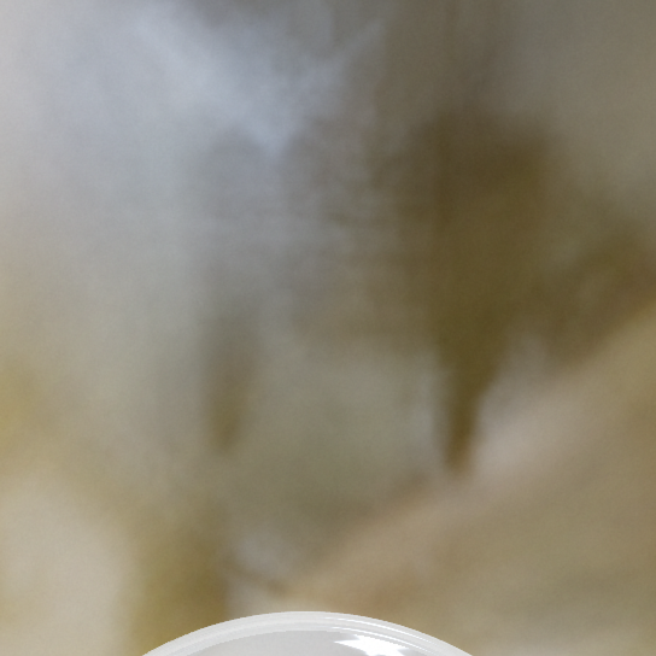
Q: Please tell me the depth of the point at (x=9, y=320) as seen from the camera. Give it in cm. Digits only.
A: 10.4
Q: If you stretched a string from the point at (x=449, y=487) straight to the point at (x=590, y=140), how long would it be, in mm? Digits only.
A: 51
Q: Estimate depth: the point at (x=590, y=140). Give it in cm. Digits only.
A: 9.1
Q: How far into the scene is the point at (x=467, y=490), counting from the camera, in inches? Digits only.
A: 4.5
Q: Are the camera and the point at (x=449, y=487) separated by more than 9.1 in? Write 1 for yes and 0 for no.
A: 0
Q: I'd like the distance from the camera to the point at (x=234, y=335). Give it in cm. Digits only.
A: 10.4
